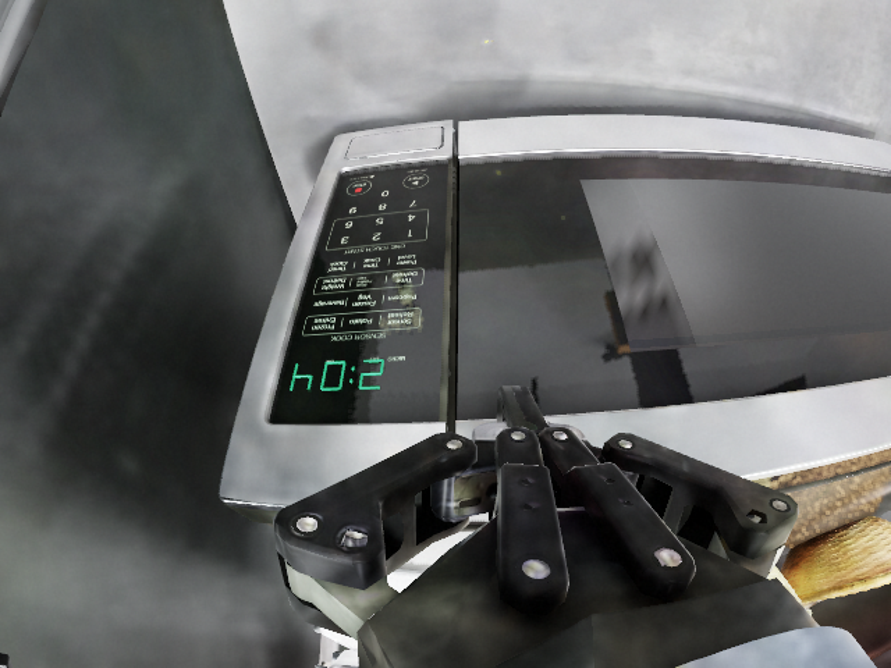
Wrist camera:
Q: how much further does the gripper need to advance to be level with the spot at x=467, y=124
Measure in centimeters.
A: approx. 20.6 cm
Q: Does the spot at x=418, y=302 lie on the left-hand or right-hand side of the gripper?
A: left
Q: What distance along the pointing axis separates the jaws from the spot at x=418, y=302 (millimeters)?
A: approx. 62 mm
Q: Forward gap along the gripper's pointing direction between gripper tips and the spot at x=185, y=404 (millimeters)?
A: approx. 90 mm
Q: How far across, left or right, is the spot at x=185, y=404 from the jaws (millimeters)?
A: 192 mm to the left
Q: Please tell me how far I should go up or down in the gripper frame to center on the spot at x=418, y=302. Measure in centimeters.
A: 2.7 cm up
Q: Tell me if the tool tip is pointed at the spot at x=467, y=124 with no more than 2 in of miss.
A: no
